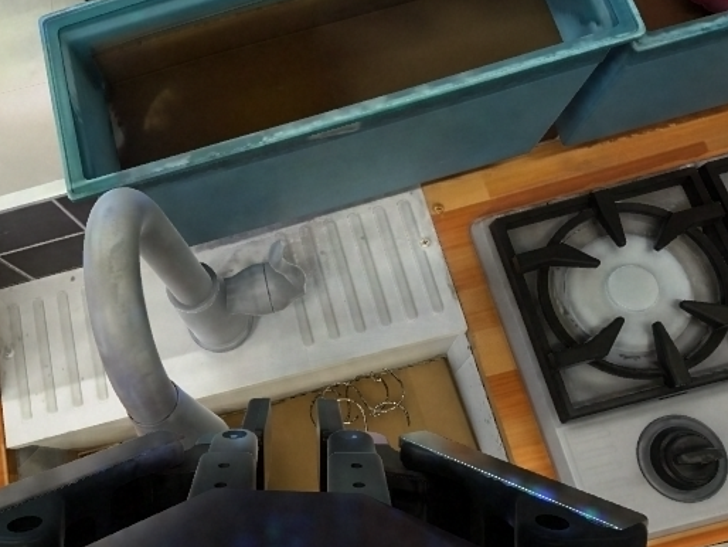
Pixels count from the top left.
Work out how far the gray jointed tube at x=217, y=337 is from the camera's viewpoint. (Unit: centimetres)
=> I'd estimate 38.1 cm.
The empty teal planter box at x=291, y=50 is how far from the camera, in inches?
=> Looks like 12.9 in.
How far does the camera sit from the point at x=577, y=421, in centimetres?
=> I'd say 37.8 cm.
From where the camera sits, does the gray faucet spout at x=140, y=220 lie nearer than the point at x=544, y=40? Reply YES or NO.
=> YES
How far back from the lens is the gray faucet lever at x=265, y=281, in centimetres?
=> The gray faucet lever at x=265, y=281 sits about 35.5 cm away.
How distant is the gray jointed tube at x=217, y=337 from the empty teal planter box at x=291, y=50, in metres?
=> Best guess: 0.179 m.
